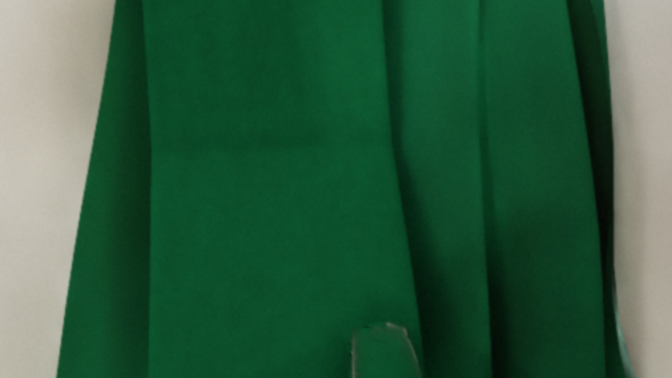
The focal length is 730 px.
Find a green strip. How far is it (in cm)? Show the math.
Pixel: (274, 115)
Opposite edges: (149, 300), (413, 277)
Span in pixels = √((413 − 149)² + (300 − 277)²) = 265 px
True span ≈ 4.0 cm
Depth = focal length × true span / span in pixels = 730 × 4.0 / 265 = 11.0 cm
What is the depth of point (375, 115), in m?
0.12
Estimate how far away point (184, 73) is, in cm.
12.1
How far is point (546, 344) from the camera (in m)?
0.12
